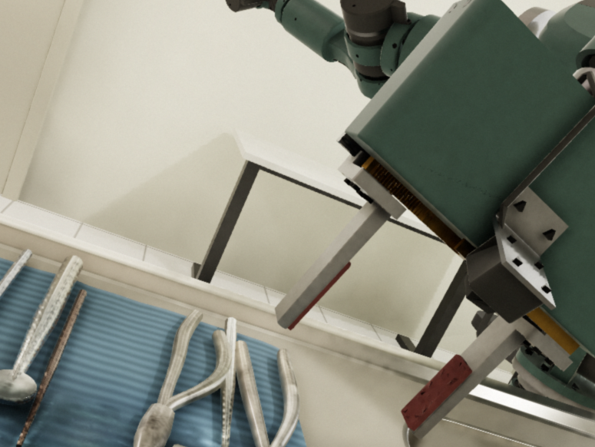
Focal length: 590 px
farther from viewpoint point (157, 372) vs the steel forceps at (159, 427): point (157, 372)
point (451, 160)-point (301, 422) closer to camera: point (451, 160)
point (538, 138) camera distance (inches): 9.5
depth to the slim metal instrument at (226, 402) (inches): 11.4
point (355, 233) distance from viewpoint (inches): 10.0
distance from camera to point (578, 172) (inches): 9.7
